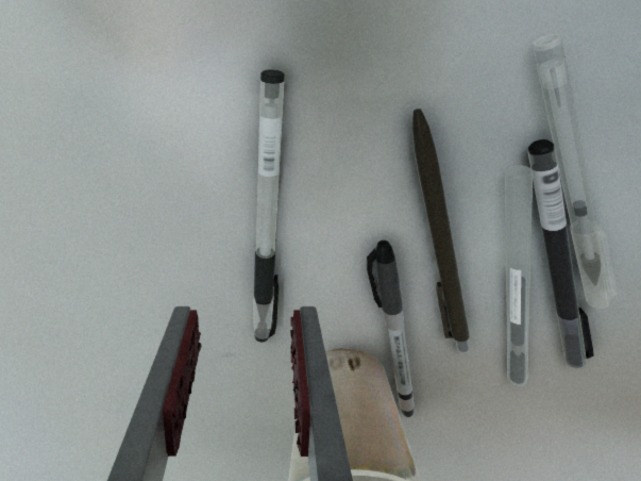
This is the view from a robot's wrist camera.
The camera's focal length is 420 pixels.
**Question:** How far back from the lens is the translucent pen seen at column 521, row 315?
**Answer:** 23.3 cm

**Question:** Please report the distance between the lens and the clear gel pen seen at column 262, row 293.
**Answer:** 21.7 cm

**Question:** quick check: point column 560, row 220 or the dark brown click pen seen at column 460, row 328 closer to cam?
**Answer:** point column 560, row 220

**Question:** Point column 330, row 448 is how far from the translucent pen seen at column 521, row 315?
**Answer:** 16.4 cm

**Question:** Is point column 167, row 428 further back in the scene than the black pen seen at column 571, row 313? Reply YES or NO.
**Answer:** NO

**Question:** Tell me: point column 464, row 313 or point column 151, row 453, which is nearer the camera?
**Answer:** point column 151, row 453

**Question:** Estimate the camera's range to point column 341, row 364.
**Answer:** 25.0 cm

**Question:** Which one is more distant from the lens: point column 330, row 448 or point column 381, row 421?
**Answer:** point column 381, row 421

